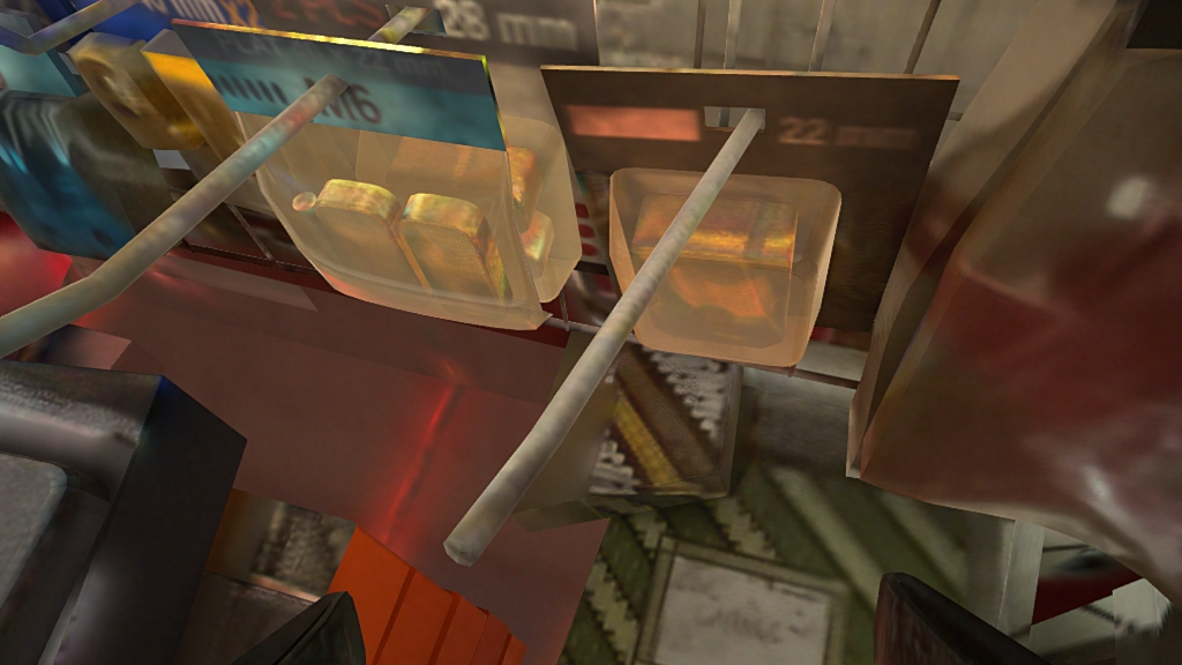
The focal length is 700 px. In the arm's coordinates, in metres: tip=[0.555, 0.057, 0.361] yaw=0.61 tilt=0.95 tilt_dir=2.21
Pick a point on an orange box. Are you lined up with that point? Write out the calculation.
Orange box: pixel (408, 625)
Going straight down, the gripper lands: below the picture
Error right in the picture ~ -0.067 m
Error up in the picture ~ 0.023 m
Picture right, in the arm's axes = (cos(yaw), sin(yaw)) = (cos(0.61), sin(0.61)) = (0.820, 0.573)
Picture up, in the arm's axes = (-sin(yaw), cos(yaw)) = (-0.573, 0.820)
Move = error right * picture right + error up * picture up = -0.067 * (0.820, 0.573) + 0.023 * (-0.573, 0.820) = (-0.068, -0.020) m
Target = tip + move = (0.555, 0.057) + (-0.068, -0.020) = (0.487, 0.037) m
Length of the move = sqrt((-0.068)**2 + (-0.020)**2) = 0.071 m
Lined up (within 0.02 m)? 0.071 >= 0.02, so no
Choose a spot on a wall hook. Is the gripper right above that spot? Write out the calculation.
Wall hook: pixel (113, 274)
Going straight down, the gripper lands: below the picture
Error right in the picture ~ -0.067 m
Error up in the picture ~ 0.047 m
Picture right, in the arm's axes = (cos(yaw), sin(yaw)) = (cos(0.61), sin(0.61)) = (0.820, 0.573)
Picture up, in the arm's axes = (-sin(yaw), cos(yaw)) = (-0.573, 0.820)
Move = error right * picture right + error up * picture up = -0.067 * (0.820, 0.573) + 0.047 * (-0.573, 0.820) = (-0.082, 0.000) m
Target = tip + move = (0.555, 0.057) + (-0.082, 0.000) = (0.473, 0.057) m
Length of the move = sqrt((-0.082)**2 + 0.000**2) = 0.082 m
Lined up (within 0.02 m)? 0.082 >= 0.02, so no
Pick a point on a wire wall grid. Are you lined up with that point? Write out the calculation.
Wire wall grid: pixel (311, 271)
Going straight down, the gripper lands: below the picture
Error right in the picture ~ -0.144 m
Error up in the picture ~ 0.191 m
Picture right, in the arm's axes = (cos(yaw), sin(yaw)) = (cos(0.61), sin(0.61)) = (0.820, 0.573)
Picture up, in the arm's axes = (-sin(yaw), cos(yaw)) = (-0.573, 0.820)
Move = error right * picture right + error up * picture up = -0.144 * (0.820, 0.573) + 0.191 * (-0.573, 0.820) = (-0.228, 0.074) m
Target = tip + move = (0.555, 0.057) + (-0.228, 0.074) = (0.327, 0.131) m
Length of the move = sqrt((-0.228)**2 + 0.074**2) = 0.240 m
Lined up (within 0.02 m)? 0.240 >= 0.02, so no
